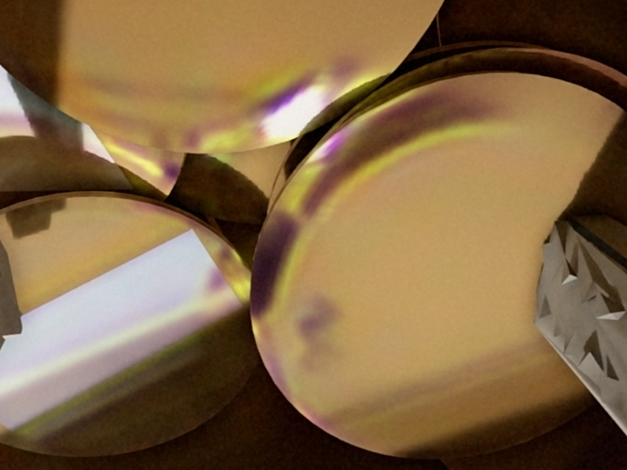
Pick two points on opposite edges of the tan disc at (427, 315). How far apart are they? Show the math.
Physical size ≈ 5.6 cm
Endpoints: (371, 450), (531, 73)
Size in pixels = √((531 - 371)² + (450 - 73)²) = 410 px
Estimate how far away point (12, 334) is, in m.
0.070
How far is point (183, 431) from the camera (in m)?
0.108
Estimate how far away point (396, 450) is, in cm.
8.2
